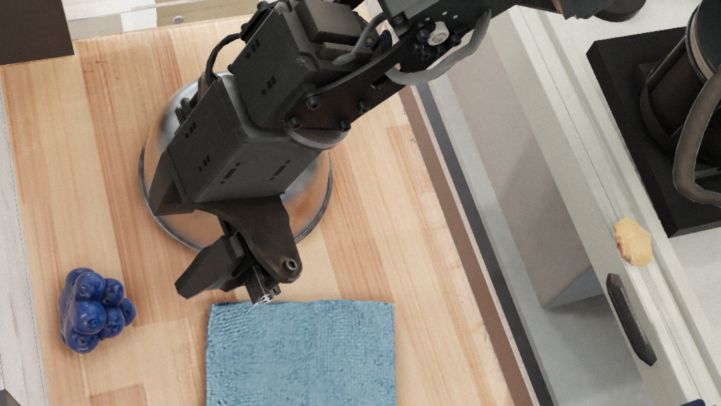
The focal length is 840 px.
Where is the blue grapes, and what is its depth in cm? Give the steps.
Location: (83, 317)
Endpoints: (68, 272), (107, 338)
Apparent span = √((107 - 68)² + (338 - 272)²) = 77 px
True span ≈ 4.2 cm
Distance from the camera = focal length · true span / apparent span = 840 · 4.2 / 77 = 45.8 cm
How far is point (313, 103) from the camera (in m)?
0.280
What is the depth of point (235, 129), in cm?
30.0
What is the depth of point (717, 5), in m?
0.512
